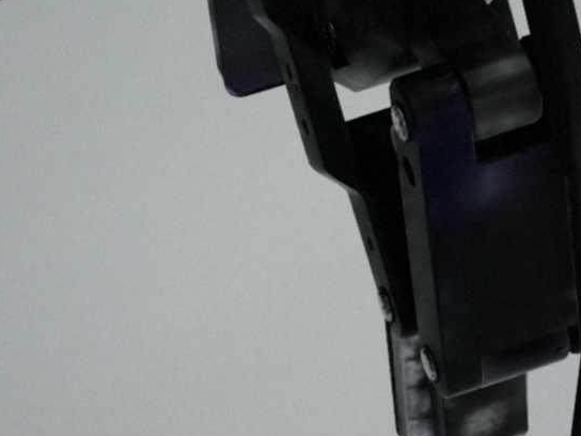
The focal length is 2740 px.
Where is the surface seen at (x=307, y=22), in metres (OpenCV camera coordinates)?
(0.002, -0.029, 0.410)

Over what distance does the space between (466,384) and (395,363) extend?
1.55 inches

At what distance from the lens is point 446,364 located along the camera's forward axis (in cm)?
40.0

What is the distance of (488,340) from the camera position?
400mm

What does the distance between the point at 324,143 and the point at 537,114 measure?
47mm

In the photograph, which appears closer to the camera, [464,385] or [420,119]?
[420,119]

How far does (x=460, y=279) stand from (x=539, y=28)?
0.06m

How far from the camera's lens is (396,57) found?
0.40 m

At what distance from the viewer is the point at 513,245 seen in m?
0.39

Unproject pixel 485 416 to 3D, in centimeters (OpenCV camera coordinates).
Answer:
(3.2, 3.2, 44.2)

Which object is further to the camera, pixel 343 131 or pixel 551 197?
pixel 343 131

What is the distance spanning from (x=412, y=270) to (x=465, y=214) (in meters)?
0.02

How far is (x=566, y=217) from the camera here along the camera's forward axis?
389 millimetres

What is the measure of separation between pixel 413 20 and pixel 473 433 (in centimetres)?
8.6

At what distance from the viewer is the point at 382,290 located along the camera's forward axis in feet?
1.39

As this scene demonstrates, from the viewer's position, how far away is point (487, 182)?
380 millimetres

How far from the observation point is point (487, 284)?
392 mm

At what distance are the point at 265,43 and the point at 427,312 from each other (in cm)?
12.1

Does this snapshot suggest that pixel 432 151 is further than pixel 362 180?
No

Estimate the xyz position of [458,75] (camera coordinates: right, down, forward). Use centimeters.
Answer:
(2.3, -1.9, 37.2)

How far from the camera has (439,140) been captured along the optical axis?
0.37 metres
